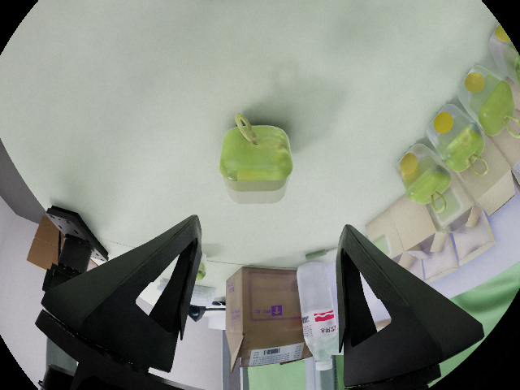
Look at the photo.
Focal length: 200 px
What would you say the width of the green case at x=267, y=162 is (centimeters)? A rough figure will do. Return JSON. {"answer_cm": 5}
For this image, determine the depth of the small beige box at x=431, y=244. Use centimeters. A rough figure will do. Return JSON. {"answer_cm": 20}
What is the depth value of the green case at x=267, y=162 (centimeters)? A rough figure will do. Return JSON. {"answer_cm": 11}
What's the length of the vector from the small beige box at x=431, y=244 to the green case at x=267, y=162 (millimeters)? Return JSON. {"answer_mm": 250}
